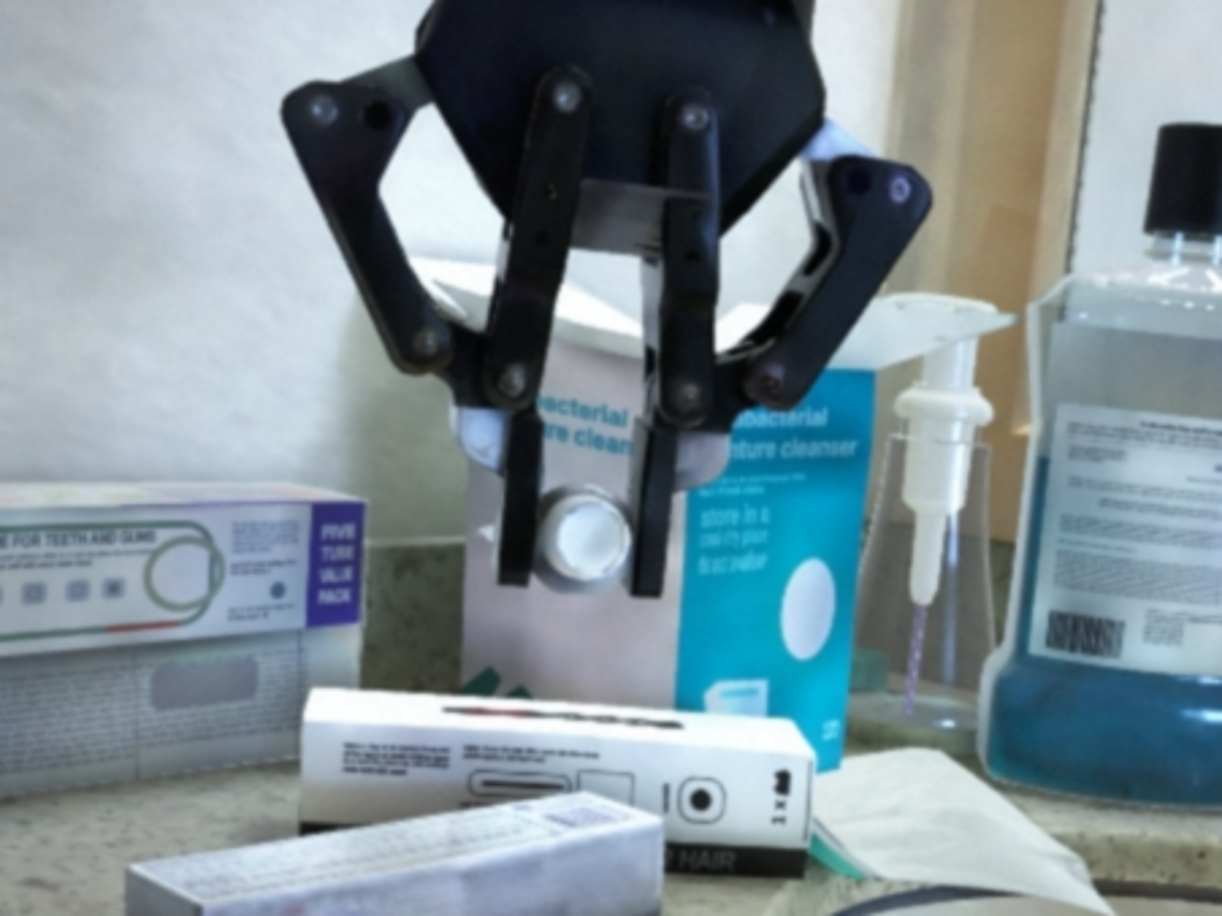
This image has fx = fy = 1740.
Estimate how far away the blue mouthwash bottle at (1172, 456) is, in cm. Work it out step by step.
True span ≈ 22.3 cm
Edge pixels: (1129, 804), (1200, 235)
Apparent span = sqrt((1200 - 1129)^2 + (804 - 235)^2) = 573 px
Distance from the camera = focal length * true span / apparent span = 1740 * 22.3 / 573 = 67.7 cm
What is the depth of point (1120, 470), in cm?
67.3
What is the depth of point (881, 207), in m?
0.367
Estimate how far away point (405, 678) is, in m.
0.719
